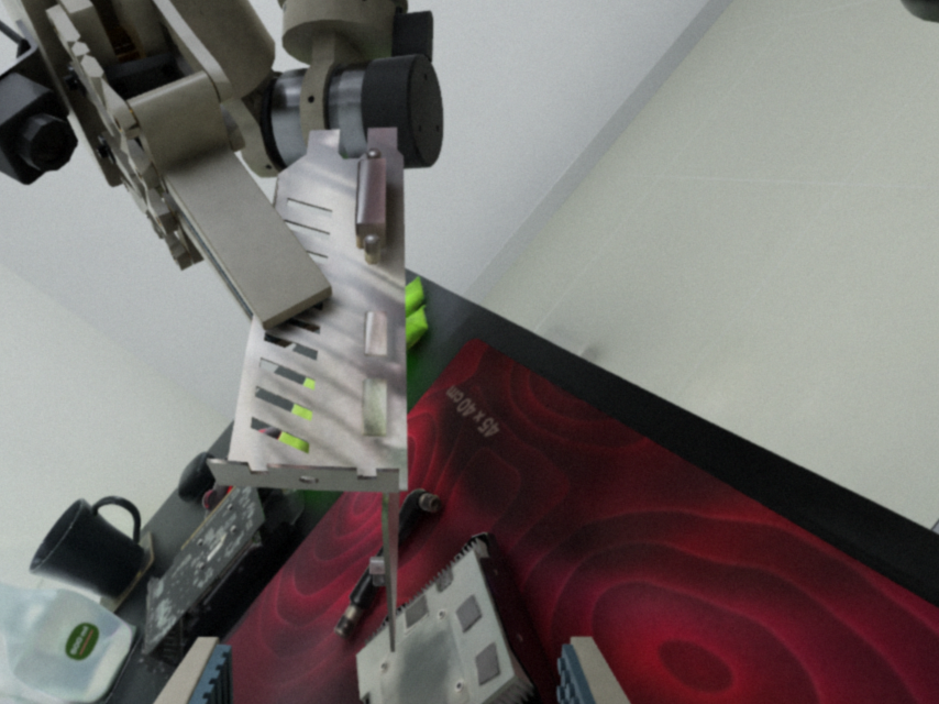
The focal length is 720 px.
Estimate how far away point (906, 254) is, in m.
1.274
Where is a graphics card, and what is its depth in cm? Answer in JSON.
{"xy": [217, 568], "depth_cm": 62.4}
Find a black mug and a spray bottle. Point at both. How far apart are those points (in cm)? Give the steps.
Black mug: pixel (73, 554), depth: about 81.3 cm
Spray bottle: pixel (55, 649), depth: about 68.3 cm
Gap in the image plane: about 6.5 cm
Depth gap = 81.3 - 68.3 = 13.0 cm
Distance = sqrt(gap in the image plane^2 + depth gap^2) = sqrt(6.5^2 + 13.0^2) = 14.5 cm
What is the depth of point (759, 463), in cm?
33.1
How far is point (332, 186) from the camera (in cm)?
21.7
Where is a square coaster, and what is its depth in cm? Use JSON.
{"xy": [116, 606], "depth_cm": 84.3}
